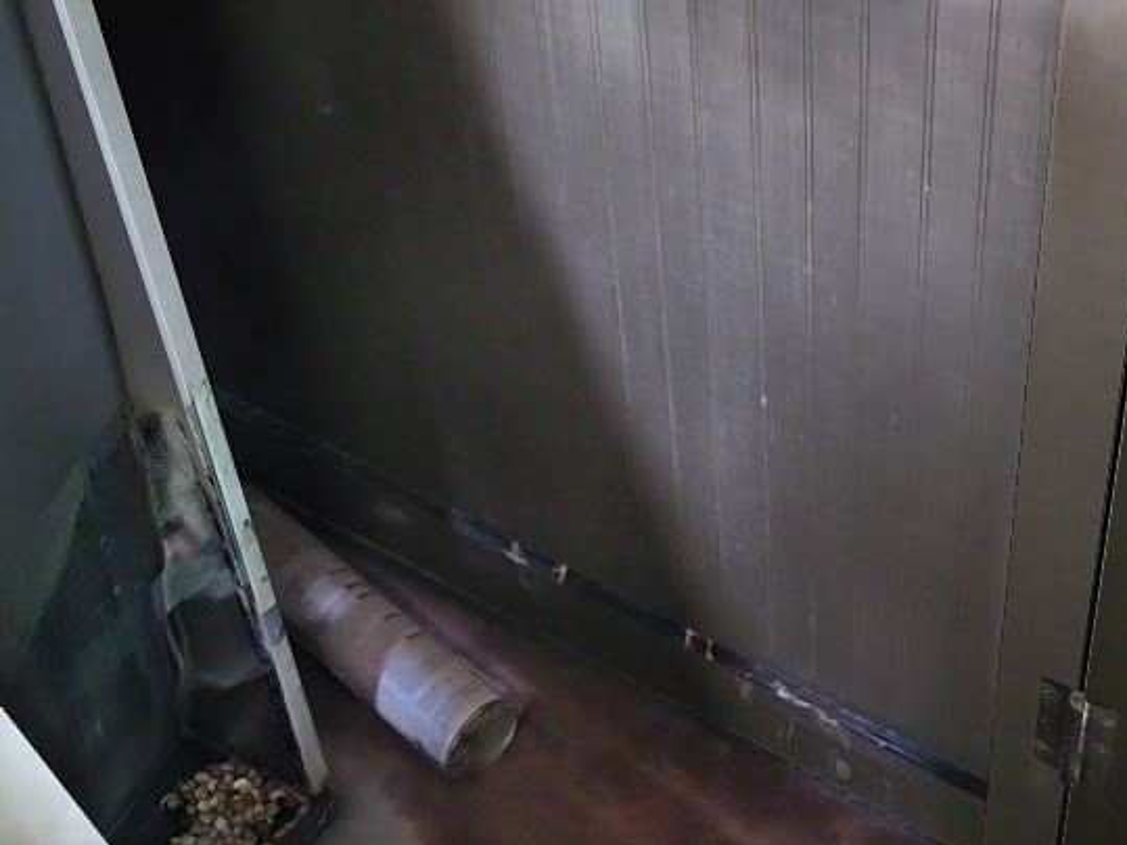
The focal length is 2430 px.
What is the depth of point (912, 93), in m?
1.103
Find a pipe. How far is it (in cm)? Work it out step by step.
Position in the image: (406, 661)
Edges: (324, 665), (383, 596)
Size in the image = √((383 - 324)² + (665 - 596)²) = 91 px
Physical size ≈ 6.0 cm
Depth = focal length × physical size / size in the image = 2430 × 6.0 / 91 = 160.2 cm
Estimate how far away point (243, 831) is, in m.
1.565
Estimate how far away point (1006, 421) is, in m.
1.227
